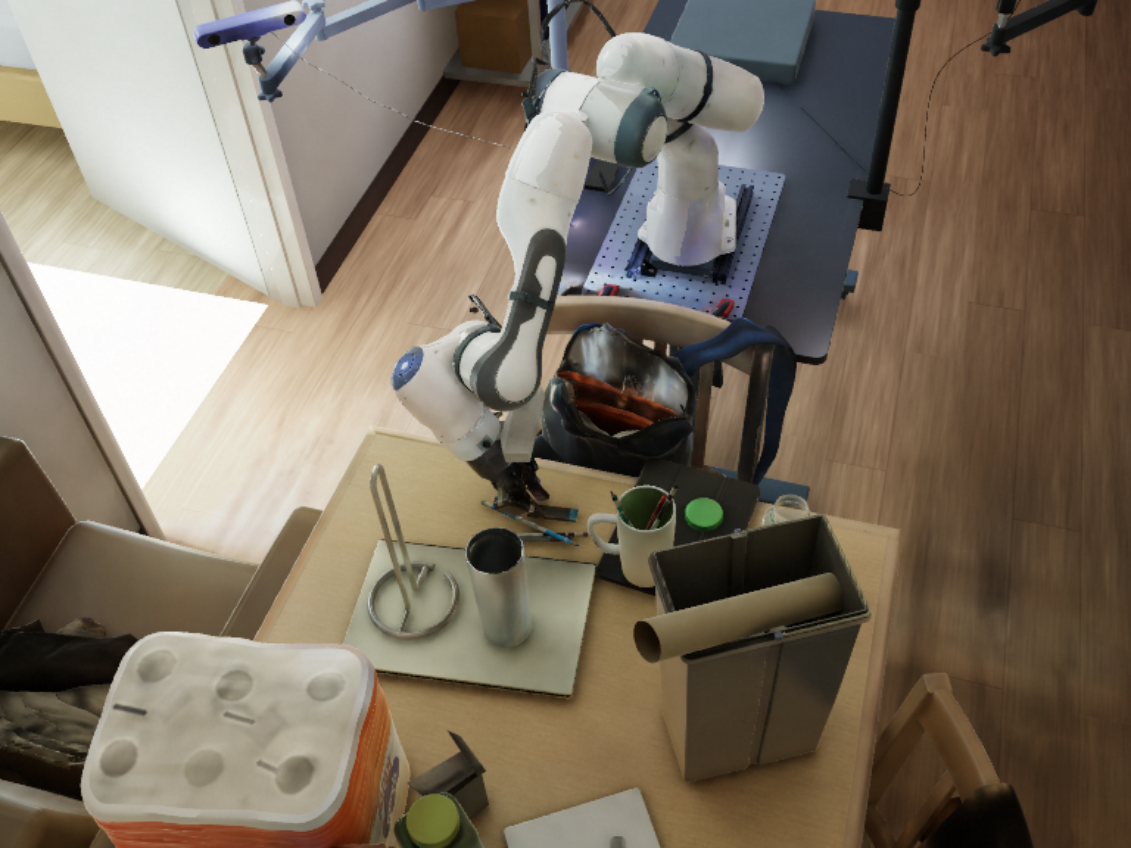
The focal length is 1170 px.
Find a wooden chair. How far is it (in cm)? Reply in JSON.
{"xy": [929, 698], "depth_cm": 153.4}
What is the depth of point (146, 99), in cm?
313.1
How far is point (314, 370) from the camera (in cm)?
322.6
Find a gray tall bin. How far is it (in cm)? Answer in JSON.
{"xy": [742, 725], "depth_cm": 145.9}
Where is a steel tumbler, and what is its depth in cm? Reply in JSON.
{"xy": [489, 554], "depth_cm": 163.4}
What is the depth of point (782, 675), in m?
1.379
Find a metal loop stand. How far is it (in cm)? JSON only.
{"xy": [416, 586], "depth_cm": 174.5}
